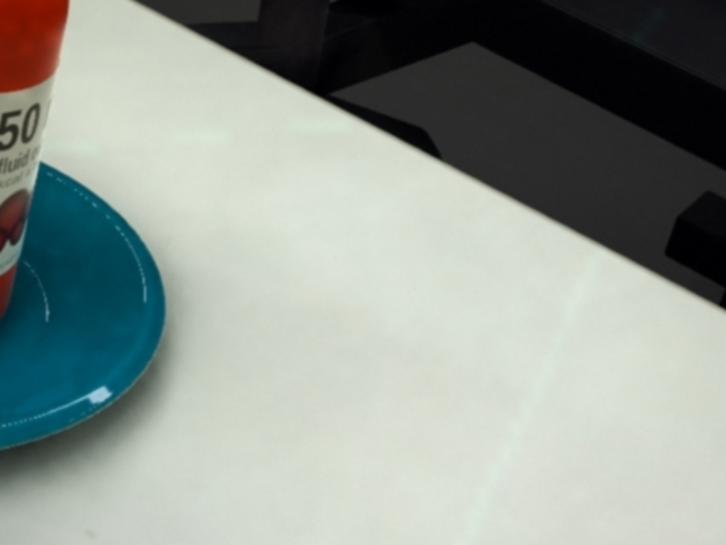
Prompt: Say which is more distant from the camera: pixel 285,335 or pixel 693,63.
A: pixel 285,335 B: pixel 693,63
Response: B

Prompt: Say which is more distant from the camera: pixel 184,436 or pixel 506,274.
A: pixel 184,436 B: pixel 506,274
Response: B

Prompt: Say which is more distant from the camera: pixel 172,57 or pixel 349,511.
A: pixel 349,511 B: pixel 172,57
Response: B

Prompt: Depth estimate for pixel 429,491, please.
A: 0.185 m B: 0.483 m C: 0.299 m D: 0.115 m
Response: C

